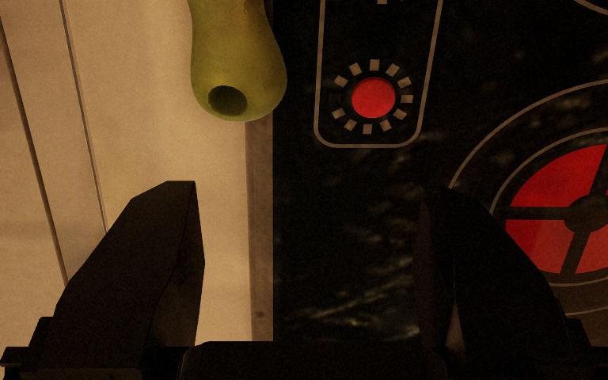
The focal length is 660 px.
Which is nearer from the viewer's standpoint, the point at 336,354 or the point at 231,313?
the point at 336,354

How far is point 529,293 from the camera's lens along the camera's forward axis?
10.3cm

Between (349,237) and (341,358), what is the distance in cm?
13.6

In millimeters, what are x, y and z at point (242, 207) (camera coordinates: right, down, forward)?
(-19, 5, 199)

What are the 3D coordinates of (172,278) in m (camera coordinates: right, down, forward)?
(-0.022, 0.014, 0.108)

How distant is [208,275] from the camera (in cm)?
21.6

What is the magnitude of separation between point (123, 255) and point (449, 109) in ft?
0.328

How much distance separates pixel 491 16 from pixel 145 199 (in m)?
0.095

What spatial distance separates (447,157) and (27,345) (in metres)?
1.250

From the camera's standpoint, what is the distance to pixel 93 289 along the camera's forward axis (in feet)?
0.343

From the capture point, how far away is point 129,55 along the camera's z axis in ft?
0.553

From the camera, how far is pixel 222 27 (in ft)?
0.463

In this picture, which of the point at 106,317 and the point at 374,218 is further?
the point at 374,218

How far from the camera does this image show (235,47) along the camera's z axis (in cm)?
14.3

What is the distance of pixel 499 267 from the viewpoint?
0.108 meters

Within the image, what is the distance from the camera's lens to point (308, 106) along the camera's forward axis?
6.86 inches

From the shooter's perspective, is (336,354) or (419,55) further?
(419,55)
